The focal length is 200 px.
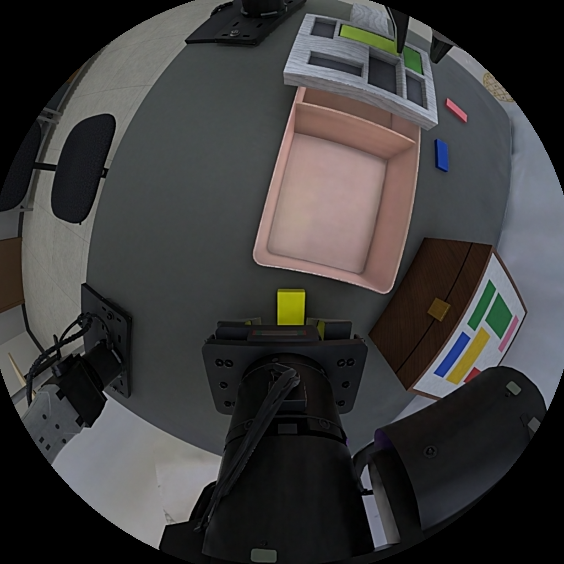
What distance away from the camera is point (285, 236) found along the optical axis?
20.5cm

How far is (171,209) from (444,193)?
1.121 feet

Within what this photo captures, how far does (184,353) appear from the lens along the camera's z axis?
0.819 ft

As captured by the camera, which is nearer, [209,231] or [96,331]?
[209,231]

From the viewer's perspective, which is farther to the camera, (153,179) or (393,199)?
(153,179)

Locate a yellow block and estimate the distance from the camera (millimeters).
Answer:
(286, 304), 212 millimeters

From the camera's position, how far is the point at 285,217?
0.657 feet

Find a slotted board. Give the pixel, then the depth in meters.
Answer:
(341,74), 0.093 meters

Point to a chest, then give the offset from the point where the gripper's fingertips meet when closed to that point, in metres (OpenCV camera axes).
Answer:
[430,318], offset (0.129, -0.013, -0.071)

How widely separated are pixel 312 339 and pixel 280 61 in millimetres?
324

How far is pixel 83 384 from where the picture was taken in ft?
0.463

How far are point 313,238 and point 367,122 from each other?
0.127 meters

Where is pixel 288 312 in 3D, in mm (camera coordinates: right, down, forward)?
(7, 32, 214)

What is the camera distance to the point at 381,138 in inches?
5.45

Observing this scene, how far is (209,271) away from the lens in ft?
0.724

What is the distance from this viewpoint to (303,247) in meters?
0.207

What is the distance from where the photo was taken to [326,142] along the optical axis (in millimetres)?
178

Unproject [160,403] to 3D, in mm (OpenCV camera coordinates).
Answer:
(-227, 227, 283)

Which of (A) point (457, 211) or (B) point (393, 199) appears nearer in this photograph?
(B) point (393, 199)

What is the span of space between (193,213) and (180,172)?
0.183 ft

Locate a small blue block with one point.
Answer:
(442, 157)
